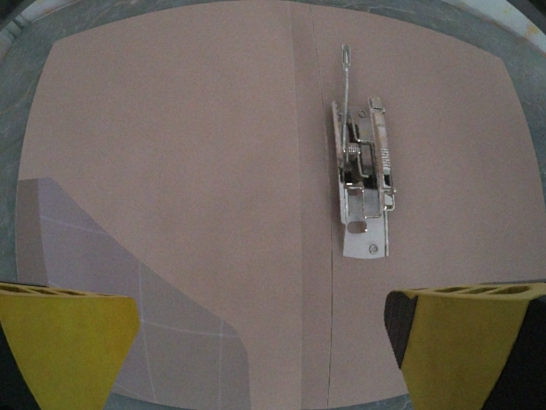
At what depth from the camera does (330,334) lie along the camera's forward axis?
0.139 meters

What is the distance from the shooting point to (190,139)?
0.495 ft

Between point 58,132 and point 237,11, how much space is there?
17.2cm

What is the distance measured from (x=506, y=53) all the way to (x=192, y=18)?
1.193 ft

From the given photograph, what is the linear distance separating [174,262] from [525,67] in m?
0.450

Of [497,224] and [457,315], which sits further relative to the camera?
[497,224]

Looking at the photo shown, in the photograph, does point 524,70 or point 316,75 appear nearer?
point 316,75

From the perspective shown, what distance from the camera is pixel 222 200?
0.483 feet

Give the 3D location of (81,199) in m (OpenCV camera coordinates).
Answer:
(-0.132, -0.004, 0.144)

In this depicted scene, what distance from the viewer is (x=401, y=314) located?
7.1 centimetres

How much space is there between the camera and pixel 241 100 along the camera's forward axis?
0.508ft

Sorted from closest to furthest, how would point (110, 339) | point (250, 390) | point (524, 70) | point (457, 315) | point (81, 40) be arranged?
point (457, 315) → point (110, 339) → point (250, 390) → point (81, 40) → point (524, 70)

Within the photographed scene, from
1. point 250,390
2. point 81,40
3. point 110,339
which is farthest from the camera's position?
point 81,40

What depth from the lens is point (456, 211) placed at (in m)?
0.152

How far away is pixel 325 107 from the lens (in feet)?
0.515

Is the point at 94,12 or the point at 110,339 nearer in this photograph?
the point at 110,339

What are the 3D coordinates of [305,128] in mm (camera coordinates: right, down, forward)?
(20, -47, 154)

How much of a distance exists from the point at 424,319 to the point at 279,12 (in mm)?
216

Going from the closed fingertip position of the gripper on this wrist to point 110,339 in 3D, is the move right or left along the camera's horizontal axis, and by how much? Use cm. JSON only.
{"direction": "left", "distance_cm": 4.7}

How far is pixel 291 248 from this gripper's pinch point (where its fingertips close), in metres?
0.064

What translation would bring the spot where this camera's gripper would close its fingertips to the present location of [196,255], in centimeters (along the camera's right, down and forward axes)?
(-3.8, -0.9, 5.7)

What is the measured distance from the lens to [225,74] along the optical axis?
0.157 m

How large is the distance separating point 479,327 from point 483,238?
0.163 metres

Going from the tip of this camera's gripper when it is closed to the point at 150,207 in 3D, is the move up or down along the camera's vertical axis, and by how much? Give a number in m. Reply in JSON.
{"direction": "up", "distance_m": 0.037}

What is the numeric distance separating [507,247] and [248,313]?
20.9 centimetres

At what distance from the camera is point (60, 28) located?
192mm

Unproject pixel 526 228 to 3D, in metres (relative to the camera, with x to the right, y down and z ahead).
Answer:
(0.228, 0.021, 0.151)
